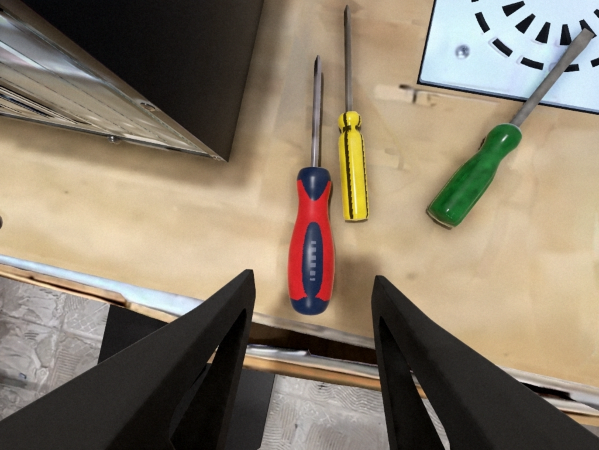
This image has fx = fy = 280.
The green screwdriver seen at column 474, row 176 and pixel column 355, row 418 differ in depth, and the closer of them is the green screwdriver seen at column 474, row 176.
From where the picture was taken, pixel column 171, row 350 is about 5.8cm away.
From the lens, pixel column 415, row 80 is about 18.8cm away.
